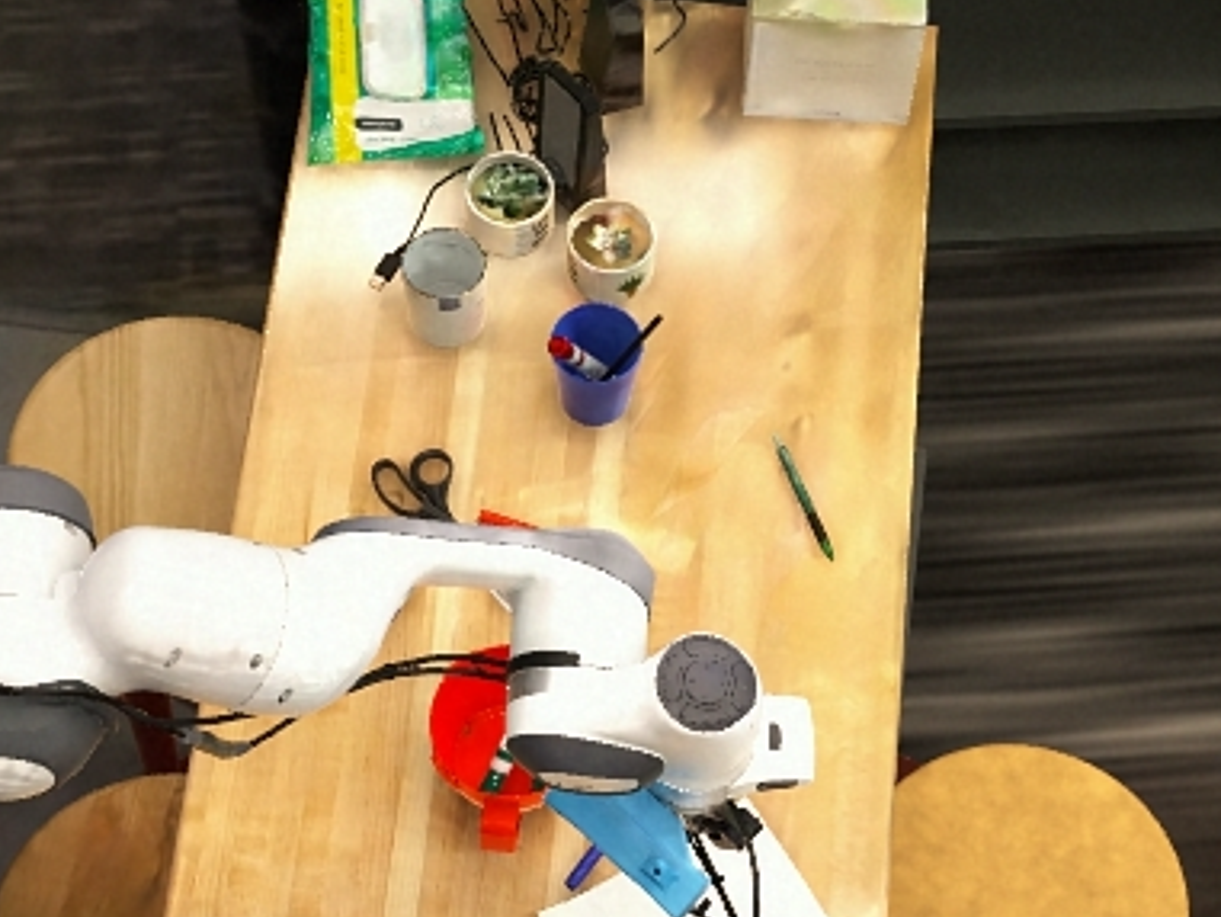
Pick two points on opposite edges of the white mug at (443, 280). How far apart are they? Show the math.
Actual size ≈ 10.8 cm
Endpoints: (443, 228), (443, 349)
Size in the image = 349 − 228 = 121 px
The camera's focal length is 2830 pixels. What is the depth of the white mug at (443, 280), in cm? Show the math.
Depth = focal length × actual size / size in the image = 2830 × 10.8 / 121 = 252.6 cm
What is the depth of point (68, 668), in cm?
175.5
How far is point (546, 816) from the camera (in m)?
2.372
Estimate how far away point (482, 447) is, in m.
2.513
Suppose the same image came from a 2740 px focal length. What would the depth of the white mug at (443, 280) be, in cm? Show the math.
Depth = focal length × actual size / size in the image = 2740 × 10.8 / 121 = 244.6 cm
